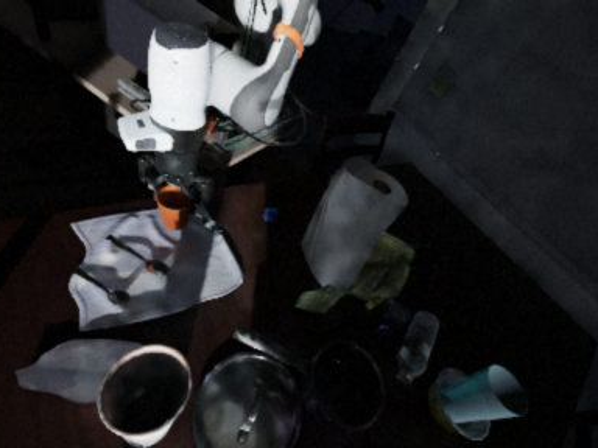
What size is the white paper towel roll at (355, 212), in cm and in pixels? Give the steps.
Real size ≈ 31.3 cm
Edge pixels: (313, 273), (384, 171)
Size in pixels = √((384 - 313)² + (273 - 171)²) = 124 px
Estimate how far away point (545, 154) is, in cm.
106.4
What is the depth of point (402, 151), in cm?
149.6
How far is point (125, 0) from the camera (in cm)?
86.3
